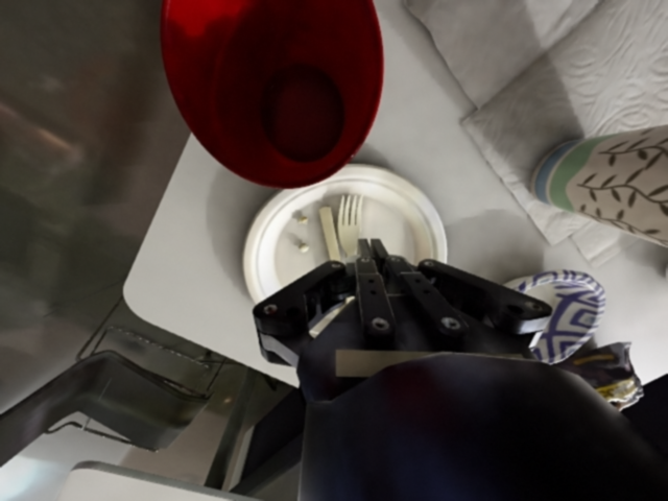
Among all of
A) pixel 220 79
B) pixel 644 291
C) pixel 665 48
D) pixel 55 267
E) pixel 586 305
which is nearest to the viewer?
pixel 220 79

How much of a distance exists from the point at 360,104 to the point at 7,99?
1.46 metres

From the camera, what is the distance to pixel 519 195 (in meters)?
0.21

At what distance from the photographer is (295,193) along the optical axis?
19.1 centimetres

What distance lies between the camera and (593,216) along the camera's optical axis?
162 mm

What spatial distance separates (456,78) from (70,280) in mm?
1755

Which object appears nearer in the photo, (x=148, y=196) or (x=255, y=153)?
(x=255, y=153)

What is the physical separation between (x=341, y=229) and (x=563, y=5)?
23.9 cm

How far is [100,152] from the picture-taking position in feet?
2.75

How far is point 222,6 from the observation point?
0.298 ft

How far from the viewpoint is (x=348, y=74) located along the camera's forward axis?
12.4 centimetres

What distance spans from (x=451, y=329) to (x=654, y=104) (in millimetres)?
310

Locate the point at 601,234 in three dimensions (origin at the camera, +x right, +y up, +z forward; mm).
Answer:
(304, 18, 234)

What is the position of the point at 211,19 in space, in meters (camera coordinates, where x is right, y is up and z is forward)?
(-0.054, 0.102, 0.091)

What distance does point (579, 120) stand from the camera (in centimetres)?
18.6

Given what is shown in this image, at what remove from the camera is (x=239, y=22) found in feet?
0.34

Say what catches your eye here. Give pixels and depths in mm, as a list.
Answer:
- chair (115, 395): 771 mm
- beige fork (348, 232): 219 mm
- beige spoon (326, 212): 211 mm

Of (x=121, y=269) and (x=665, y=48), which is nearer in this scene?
(x=665, y=48)
